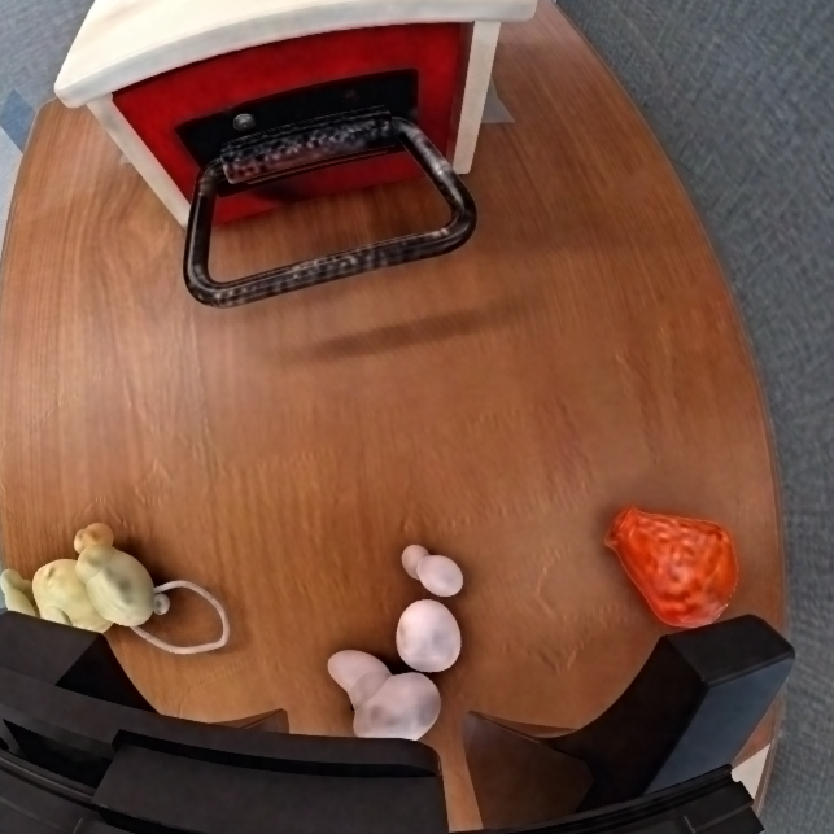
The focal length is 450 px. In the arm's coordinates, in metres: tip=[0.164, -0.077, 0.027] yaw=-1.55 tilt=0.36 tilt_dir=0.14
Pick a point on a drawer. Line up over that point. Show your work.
Drawer: pixel (345, 99)
Going straight down, the gripper lands at: (376, 717)
Gap right in the picture ≈ -0.012 m
Gap up in the picture ≈ 0.209 m
Picture right, in the arm's axes = (cos(yaw), sin(yaw)) = (cos(-1.55), sin(-1.55)) = (0.021, -1.000)
Picture up, in the arm's axes = (-sin(yaw), cos(yaw)) = (1.000, 0.021)
Move = gap right · picture right + gap up · picture up = -0.012 · (0.021, -1.000) + 0.209 · (1.000, 0.021) = (0.209, 0.016) m
Goal = tip + move = (0.164, -0.077) + (0.209, 0.016) = (0.373, -0.061) m
Distance to move = √(0.209² + 0.016²) = 0.210 m
Lined up before the move (within 0.02 m)? 0.210 ≥ 0.02, so no
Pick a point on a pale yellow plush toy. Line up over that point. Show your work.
Pale yellow plush toy: pixel (66, 598)
Going straight down, the gripper lands at: (376, 717)
Gap right in the picture ≈ -0.118 m
Gap up in the picture ≈ 0.034 m
Picture right, in the arm's axes = (cos(yaw), sin(yaw)) = (cos(-1.55), sin(-1.55)) = (0.021, -1.000)
Picture up, in the arm's axes = (-sin(yaw), cos(yaw)) = (1.000, 0.021)
Move = gap right · picture right + gap up · picture up = -0.118 · (0.021, -1.000) + 0.034 · (1.000, 0.021) = (0.032, 0.119) m
Goal = tip + move = (0.164, -0.077) + (0.032, 0.119) = (0.196, 0.042) m
Distance to move = √(0.032² + 0.119²) = 0.123 m
Lined up before the move (within 0.02 m)? 0.123 ≥ 0.02, so no
